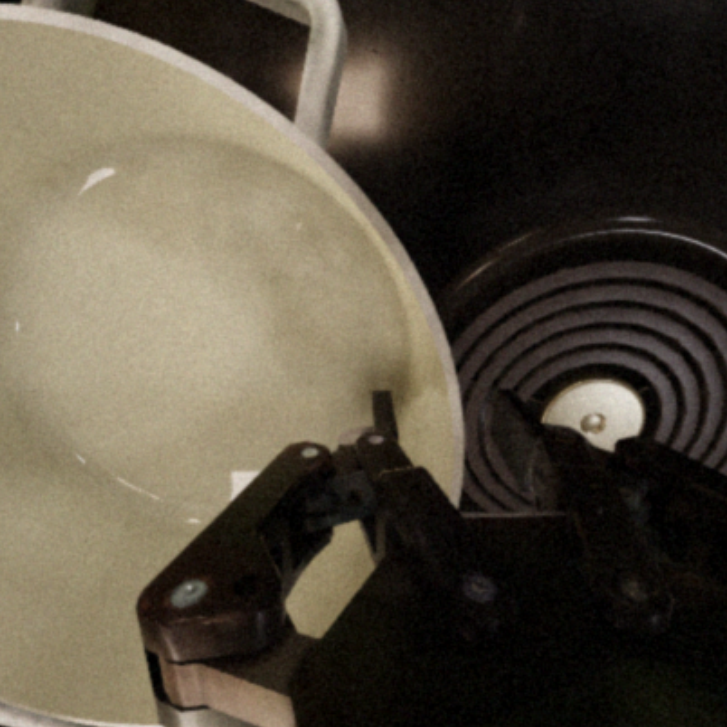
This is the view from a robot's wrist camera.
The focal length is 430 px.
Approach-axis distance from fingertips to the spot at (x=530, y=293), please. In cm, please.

Around 5.5 centimetres

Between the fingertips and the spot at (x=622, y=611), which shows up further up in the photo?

The fingertips

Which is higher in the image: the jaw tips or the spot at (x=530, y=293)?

The spot at (x=530, y=293)

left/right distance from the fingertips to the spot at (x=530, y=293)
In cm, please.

5.4 centimetres right

